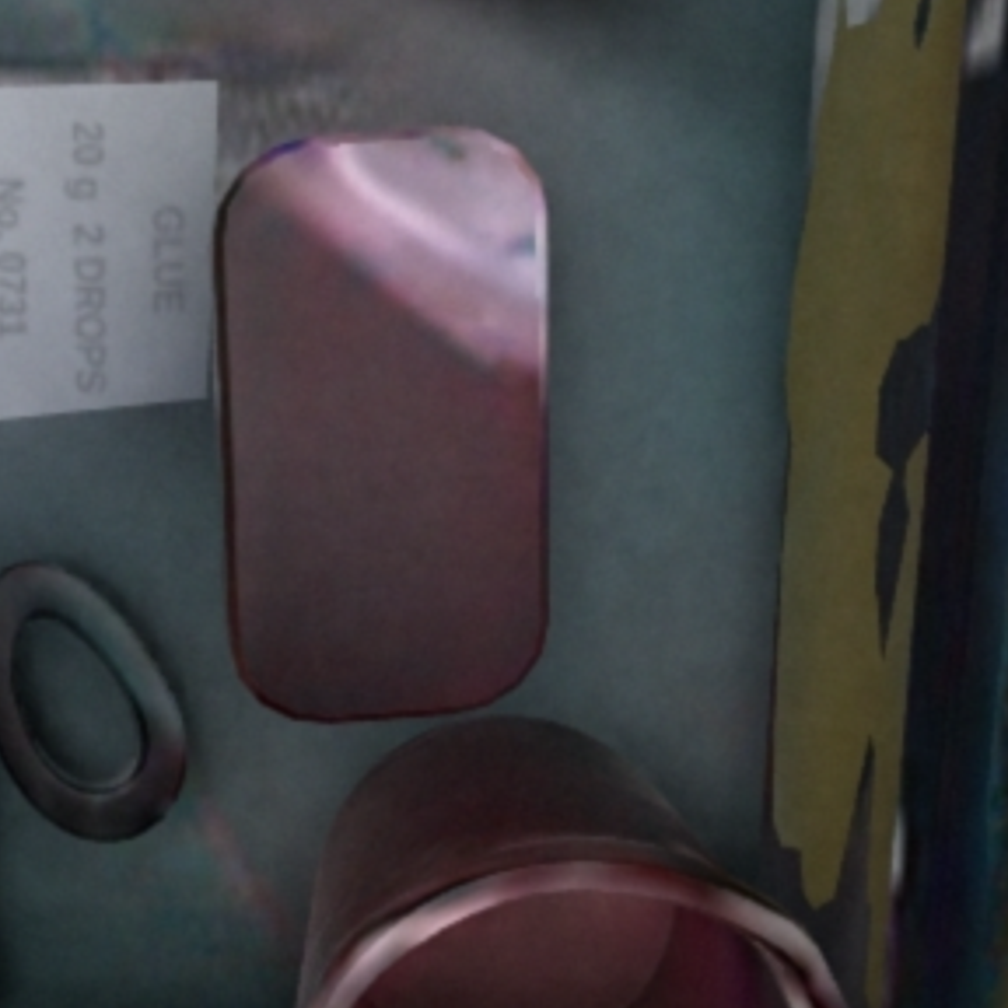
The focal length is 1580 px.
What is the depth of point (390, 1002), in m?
0.266
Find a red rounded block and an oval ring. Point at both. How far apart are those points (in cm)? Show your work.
Red rounded block: pixel (355, 365), depth ≈ 21.7 cm
Oval ring: pixel (131, 796), depth ≈ 24.6 cm
Difference in the image plane ≈ 7.1 cm
Depth difference = 24.6 - 21.7 = 2.9 cm
Distance = √(difference in the image plane² + depth difference²) = √(7.1² + 2.9²) = 7.7 cm
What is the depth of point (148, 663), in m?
0.243
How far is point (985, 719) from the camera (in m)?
0.169
